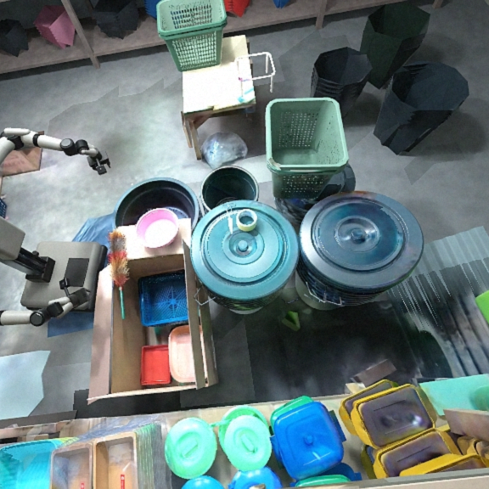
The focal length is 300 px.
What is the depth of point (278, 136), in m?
1.68
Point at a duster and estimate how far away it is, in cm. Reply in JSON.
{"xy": [116, 270], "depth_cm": 160.4}
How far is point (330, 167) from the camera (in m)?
1.32
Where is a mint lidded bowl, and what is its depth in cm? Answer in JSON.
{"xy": [184, 446], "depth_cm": 112.8}
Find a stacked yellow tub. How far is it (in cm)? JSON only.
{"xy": [390, 460], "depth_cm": 91.5}
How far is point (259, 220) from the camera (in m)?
1.46
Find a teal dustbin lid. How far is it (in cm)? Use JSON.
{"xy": [272, 261], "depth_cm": 136.2}
